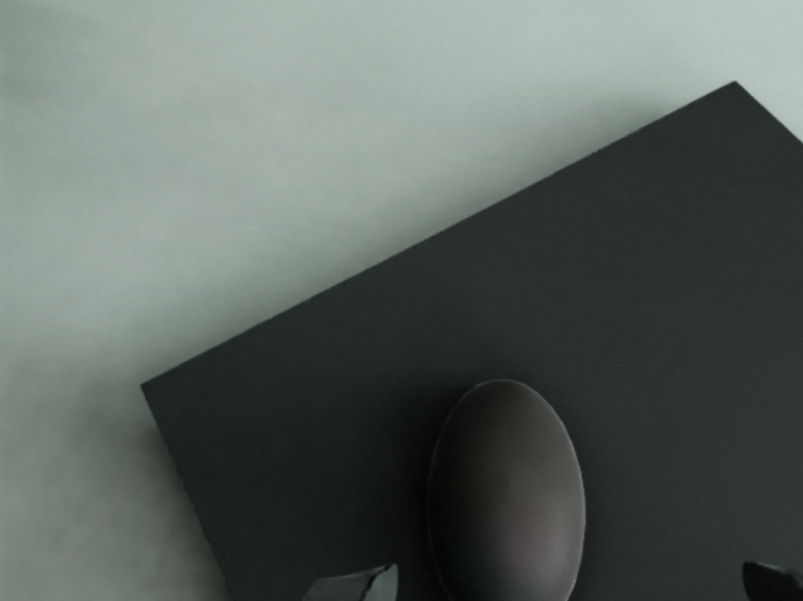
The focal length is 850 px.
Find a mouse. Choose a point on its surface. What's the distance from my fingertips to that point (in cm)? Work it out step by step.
Where the fingertips would meet: pixel (566, 568), depth ≈ 22.3 cm
Mouse: pixel (505, 495), depth ≈ 29.5 cm
Forward = object depth − fingertip depth = 29.5 − 22.3 = 7.2 cm
Right of the fingertips ≈ -1.1 cm
Down from the fingertips ≈ -0.2 cm
Distance = √(forward² + right² + down²) = √(7.2² + (-1.1)² + (-0.2)²) = 7.3 cm
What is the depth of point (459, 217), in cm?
43.4
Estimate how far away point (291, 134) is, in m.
0.475
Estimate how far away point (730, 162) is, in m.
0.406
